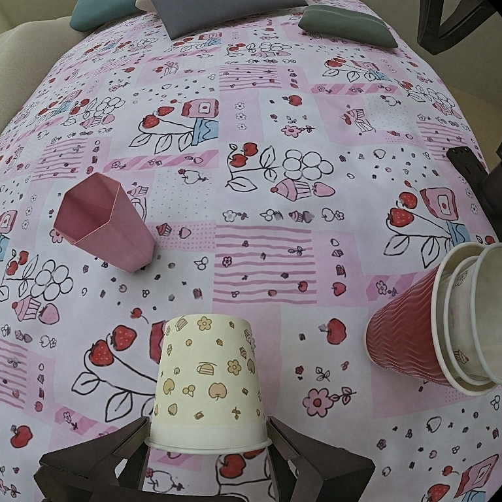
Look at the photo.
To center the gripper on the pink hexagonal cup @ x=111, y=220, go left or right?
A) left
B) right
A

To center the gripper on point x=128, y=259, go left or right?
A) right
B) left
B

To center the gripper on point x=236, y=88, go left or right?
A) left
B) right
B

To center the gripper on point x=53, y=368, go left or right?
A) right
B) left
B

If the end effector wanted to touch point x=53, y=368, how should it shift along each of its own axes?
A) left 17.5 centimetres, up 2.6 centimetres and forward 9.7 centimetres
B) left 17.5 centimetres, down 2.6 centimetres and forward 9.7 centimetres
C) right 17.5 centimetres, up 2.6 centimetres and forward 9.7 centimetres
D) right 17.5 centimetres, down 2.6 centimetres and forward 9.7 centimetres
B

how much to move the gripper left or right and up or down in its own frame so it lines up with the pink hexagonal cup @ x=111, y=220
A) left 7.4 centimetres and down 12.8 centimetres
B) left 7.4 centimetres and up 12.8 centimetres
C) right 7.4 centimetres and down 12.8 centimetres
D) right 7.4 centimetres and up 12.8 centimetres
B

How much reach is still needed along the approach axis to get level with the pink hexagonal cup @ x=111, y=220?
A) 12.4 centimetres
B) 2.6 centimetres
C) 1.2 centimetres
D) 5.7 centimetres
D

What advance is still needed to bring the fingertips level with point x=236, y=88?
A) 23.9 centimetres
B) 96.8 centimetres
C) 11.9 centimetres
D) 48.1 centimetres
A

